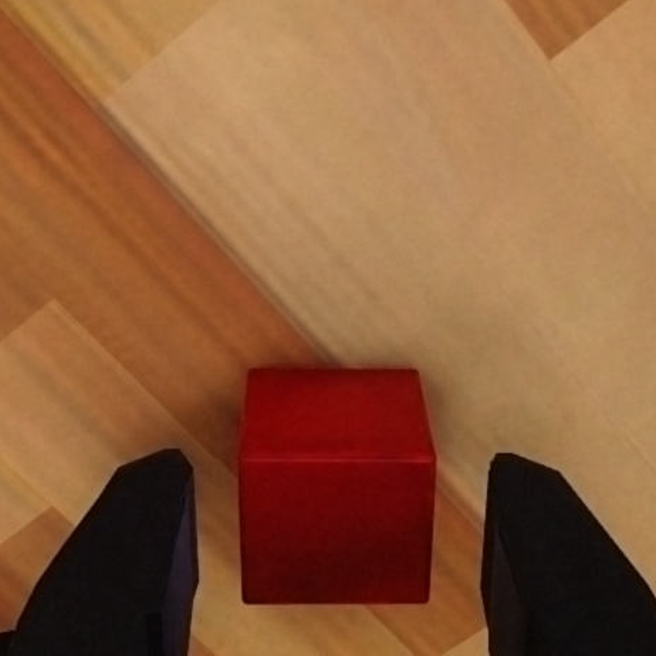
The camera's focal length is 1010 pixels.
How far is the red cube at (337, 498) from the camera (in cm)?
16.7
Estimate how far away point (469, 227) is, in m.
0.17
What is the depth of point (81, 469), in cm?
18.6
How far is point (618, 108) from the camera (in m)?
0.16
